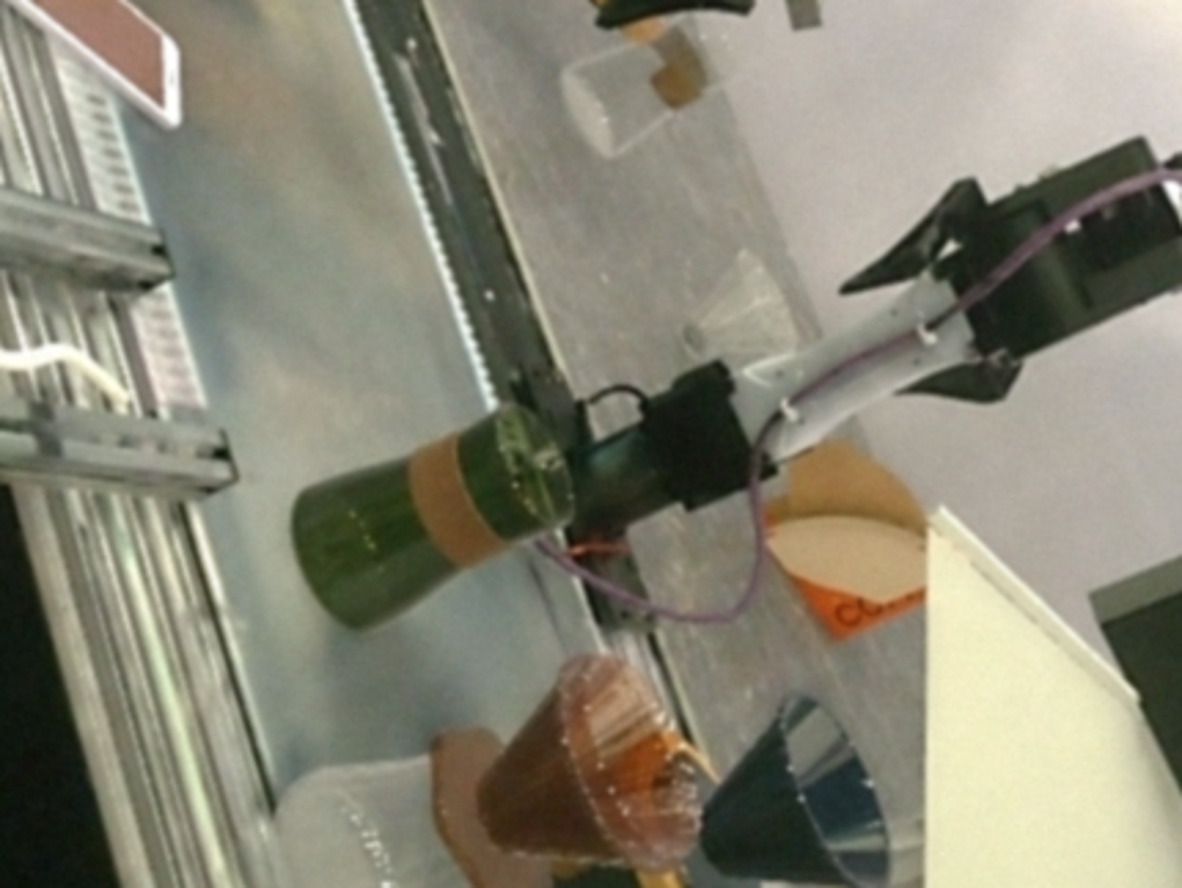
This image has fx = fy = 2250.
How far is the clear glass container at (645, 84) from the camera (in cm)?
198.0
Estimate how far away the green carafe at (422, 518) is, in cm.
122.0
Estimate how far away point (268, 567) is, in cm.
117.3
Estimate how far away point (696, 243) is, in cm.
207.3
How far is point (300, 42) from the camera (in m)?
1.500
